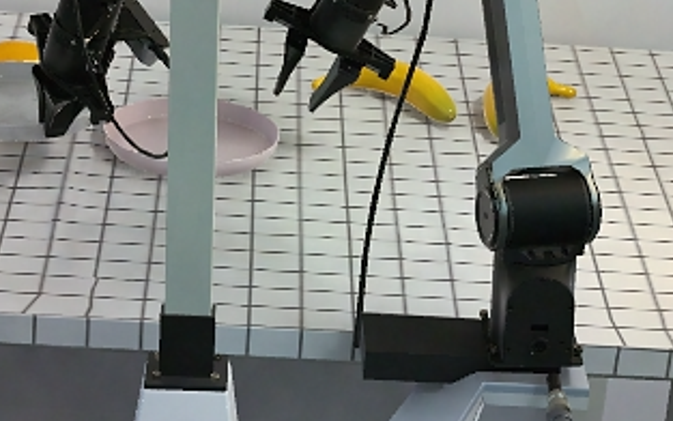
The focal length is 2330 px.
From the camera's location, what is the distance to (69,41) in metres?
2.185

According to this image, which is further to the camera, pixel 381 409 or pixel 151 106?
pixel 381 409

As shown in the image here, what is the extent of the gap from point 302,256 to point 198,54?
15.83 inches

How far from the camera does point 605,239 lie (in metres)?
2.308

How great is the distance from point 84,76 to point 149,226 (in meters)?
0.161

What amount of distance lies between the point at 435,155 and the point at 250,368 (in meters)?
0.624

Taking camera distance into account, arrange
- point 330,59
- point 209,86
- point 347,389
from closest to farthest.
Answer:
point 209,86 → point 330,59 → point 347,389

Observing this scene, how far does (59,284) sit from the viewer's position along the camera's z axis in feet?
6.979

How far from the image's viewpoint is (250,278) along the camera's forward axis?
2168 mm

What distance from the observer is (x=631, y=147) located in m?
2.542

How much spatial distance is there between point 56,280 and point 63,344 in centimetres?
8.0

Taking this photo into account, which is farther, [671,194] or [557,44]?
[557,44]

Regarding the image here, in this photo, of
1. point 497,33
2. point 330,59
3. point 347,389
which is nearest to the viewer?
point 497,33

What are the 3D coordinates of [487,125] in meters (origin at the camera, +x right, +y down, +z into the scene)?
(0.166, -0.094, 2.567)

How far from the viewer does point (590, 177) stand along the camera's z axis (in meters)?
1.990

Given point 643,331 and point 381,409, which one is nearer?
point 643,331

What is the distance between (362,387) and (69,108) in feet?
2.858

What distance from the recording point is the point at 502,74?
2001 millimetres

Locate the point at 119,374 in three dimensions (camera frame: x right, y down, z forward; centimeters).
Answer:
(-28.0, 21.2, 299.9)

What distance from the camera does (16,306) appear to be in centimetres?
208.1

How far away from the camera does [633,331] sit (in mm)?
2125

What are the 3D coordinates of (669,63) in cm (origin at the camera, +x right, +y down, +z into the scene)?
(40.0, -17.7, 279.9)

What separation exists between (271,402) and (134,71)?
0.576m
